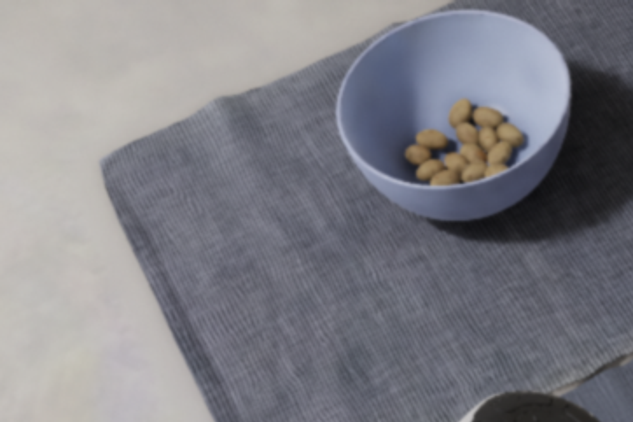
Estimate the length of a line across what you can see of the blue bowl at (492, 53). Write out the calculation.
Physical size ≈ 15.2 cm
Edges: (337, 115), (570, 115)
Size in pixels = 570 - 337 = 233 px
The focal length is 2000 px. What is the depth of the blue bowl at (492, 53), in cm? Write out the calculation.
Distance = focal length · physical size / size in pixels = 2000 · 15.2 / 233 = 130.5 cm
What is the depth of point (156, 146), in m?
1.378
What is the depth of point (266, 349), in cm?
127.0
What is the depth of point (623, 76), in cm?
136.2
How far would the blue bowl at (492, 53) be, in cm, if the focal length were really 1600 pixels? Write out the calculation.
Distance = focal length · physical size / size in pixels = 1600 · 15.2 / 233 = 104.4 cm
